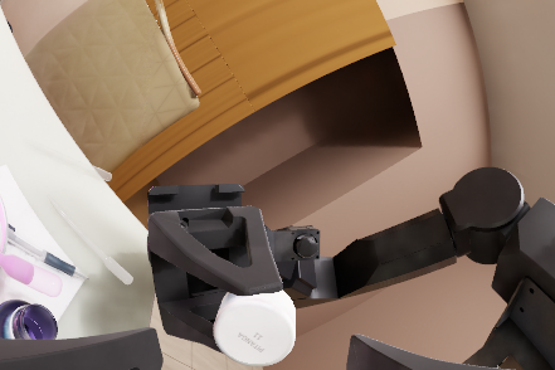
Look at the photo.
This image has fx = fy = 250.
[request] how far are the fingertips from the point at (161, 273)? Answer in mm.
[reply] 86 mm
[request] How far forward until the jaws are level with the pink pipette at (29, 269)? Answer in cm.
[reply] 2.0 cm
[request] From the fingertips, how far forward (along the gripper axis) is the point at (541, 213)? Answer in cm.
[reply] 13.5 cm
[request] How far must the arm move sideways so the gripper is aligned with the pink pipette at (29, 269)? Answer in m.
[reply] left by 0.130 m
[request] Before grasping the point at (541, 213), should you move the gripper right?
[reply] yes
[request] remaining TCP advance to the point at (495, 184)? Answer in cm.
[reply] 20.7 cm
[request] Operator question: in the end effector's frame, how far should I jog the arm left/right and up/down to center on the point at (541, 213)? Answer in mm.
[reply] right by 355 mm / up by 27 mm
